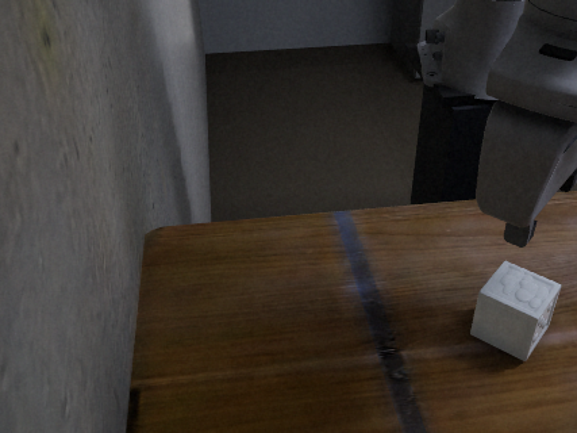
Q: Which is closer to the camera if you compare the small white cube near (523, 314) and the spot at (29, 221)?
A: The spot at (29, 221)
Q: Distance of the spot at (95, 429) from camera < 30 cm?
A: No
Q: What's the spatial distance between the small white cube near (523, 314) and the spot at (330, 302) in cm?
A: 18.0 cm
